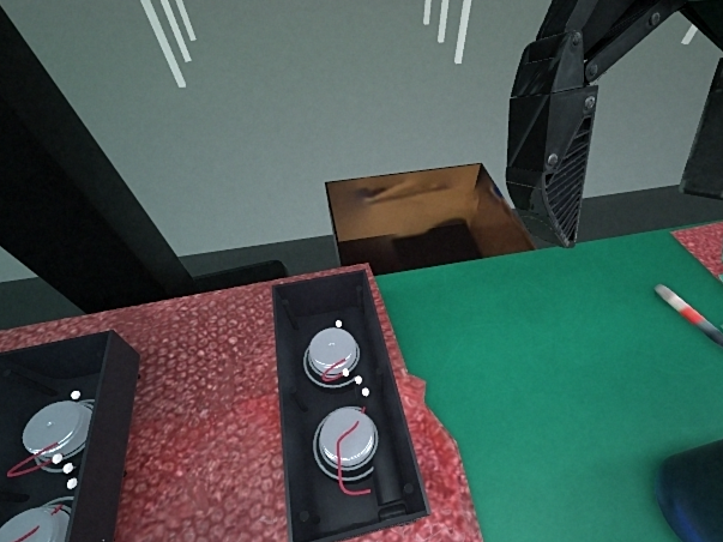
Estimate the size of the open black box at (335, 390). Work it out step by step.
Real span ≈ 22.9 cm
Edge pixels: (315, 278), (361, 535)
Span in the image = √((361 − 315)² + (535 − 278)²) = 261 px
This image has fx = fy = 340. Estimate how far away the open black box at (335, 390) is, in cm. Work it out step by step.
Depth = focal length × real span ÷ span in the image = 340 × 22.9 ÷ 261 = 29.8 cm
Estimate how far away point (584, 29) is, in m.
0.134
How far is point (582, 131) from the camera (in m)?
0.147
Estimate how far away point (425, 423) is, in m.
0.315
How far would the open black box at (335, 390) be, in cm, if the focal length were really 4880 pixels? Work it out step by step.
Depth = focal length × real span ÷ span in the image = 4880 × 22.9 ÷ 261 = 428.2 cm
